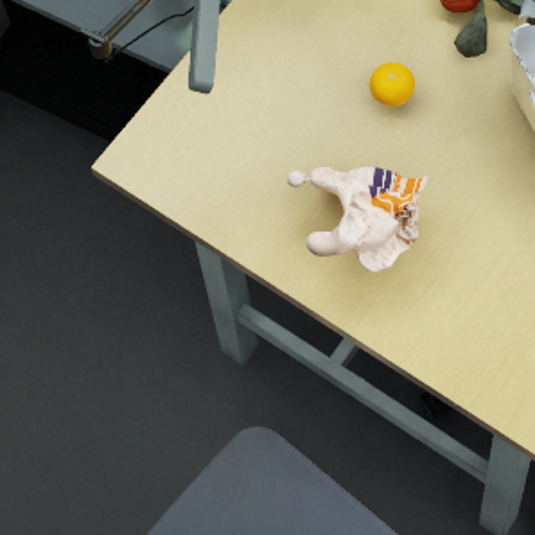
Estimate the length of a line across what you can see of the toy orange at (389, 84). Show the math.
Actual size ~ 7.4 cm
Edges: (370, 84), (414, 84)
Size in the image = 414 - 370 = 44 px
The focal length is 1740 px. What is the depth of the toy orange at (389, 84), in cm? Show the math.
Depth = focal length * actual size / size in the image = 1740 * 7.4 / 44 = 292.6 cm
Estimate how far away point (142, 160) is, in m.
2.95
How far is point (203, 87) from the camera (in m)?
2.62
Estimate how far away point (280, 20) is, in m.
3.08
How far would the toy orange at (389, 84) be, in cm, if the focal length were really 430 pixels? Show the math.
Depth = focal length * actual size / size in the image = 430 * 7.4 / 44 = 72.3 cm
